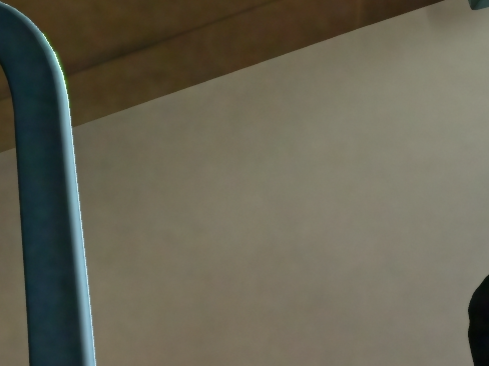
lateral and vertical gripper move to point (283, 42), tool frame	right 10.1 cm, down 8.1 cm
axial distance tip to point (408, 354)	23.9 cm
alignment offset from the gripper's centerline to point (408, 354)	right 19.1 cm, down 29.4 cm
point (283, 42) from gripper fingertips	42.7 cm
